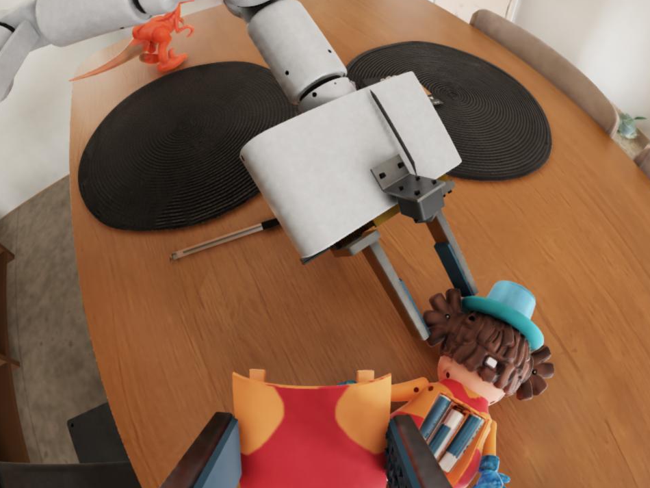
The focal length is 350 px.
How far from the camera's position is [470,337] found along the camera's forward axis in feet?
0.796

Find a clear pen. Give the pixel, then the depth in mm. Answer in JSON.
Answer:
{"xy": [230, 236], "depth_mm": 387}

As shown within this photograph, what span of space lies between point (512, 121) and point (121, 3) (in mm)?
572

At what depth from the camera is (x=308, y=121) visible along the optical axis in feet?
0.737

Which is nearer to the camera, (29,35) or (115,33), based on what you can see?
(29,35)

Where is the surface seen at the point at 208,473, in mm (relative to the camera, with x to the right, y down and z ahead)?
(-27, 54, 66)

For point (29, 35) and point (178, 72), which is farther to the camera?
point (178, 72)

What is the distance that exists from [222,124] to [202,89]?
124 mm

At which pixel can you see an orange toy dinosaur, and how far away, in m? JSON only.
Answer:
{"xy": [144, 41], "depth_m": 0.522}

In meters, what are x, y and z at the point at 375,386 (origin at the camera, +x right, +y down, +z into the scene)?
(0.015, 0.042, 0.095)

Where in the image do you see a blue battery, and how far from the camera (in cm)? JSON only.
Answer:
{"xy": [436, 447], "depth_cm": 21.4}

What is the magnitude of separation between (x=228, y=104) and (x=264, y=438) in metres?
0.535

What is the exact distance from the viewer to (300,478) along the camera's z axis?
0.293 feet

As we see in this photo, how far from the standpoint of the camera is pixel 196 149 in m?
0.469

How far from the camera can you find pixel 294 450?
3.54 inches

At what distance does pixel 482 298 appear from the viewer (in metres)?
0.257

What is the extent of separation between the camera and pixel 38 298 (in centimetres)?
118.2

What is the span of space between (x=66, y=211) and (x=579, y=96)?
208.1cm

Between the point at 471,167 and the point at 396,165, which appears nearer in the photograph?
the point at 396,165

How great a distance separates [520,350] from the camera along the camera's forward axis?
23.0 centimetres
